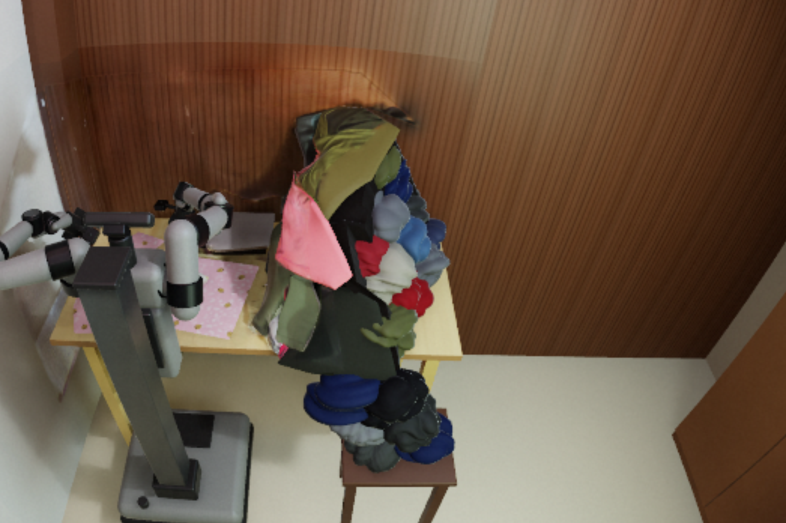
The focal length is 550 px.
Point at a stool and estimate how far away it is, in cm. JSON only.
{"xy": [420, 477], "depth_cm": 170.6}
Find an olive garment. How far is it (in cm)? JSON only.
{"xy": [361, 148], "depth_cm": 164.8}
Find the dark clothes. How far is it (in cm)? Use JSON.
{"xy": [396, 426], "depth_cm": 159.5}
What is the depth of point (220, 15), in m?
1.436
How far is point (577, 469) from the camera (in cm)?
234.2
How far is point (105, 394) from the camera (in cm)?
179.0
